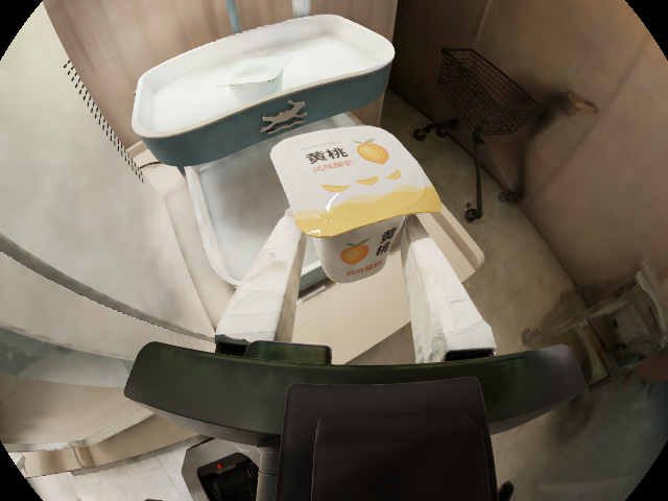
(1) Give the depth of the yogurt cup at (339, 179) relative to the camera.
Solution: The estimated depth of the yogurt cup at (339, 179) from the camera is 10.2 centimetres.
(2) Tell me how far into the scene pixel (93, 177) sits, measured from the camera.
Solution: Pixel (93, 177) appears at a camera distance of 18.4 centimetres.
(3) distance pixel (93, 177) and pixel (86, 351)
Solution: The real-world distance between pixel (93, 177) and pixel (86, 351) is approximately 19.0 centimetres.
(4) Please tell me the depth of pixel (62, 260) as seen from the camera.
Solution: Pixel (62, 260) appears at a camera distance of 10.4 centimetres.
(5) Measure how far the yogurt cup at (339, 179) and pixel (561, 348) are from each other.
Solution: distance from the yogurt cup at (339, 179) to pixel (561, 348) is roughly 9.7 centimetres
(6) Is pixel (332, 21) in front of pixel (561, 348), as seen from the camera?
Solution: nope
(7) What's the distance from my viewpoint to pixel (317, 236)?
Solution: The distance from the camera to pixel (317, 236) is 9.2 centimetres.
